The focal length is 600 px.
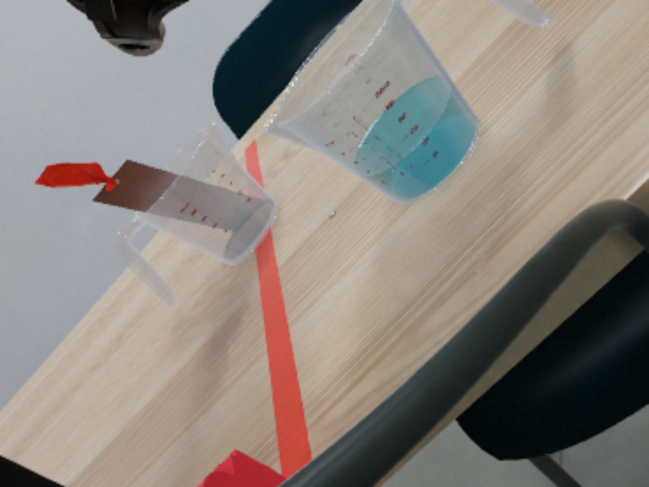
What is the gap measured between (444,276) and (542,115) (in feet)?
0.320

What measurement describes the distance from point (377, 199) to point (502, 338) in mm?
262

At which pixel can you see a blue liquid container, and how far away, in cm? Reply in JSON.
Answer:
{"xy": [428, 136], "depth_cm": 31.2}

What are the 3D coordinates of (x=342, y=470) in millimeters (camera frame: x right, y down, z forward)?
(3, 37, 101)

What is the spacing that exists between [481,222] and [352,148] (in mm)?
77

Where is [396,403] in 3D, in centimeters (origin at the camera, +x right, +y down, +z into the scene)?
(1.3, 2.9, 11.1)

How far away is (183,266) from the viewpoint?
0.636m

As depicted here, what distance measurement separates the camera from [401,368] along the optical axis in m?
0.267

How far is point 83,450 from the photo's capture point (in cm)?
52.4

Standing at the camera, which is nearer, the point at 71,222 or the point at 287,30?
the point at 287,30

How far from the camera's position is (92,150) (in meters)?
1.255

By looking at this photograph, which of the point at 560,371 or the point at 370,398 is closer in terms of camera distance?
the point at 370,398

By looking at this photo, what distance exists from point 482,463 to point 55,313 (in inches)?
33.14

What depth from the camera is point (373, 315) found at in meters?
0.308

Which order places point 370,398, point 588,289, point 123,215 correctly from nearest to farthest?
point 588,289
point 370,398
point 123,215

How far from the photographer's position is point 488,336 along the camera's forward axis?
12.5 cm

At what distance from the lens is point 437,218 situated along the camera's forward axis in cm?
31.7

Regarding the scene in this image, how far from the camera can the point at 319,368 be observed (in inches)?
12.52
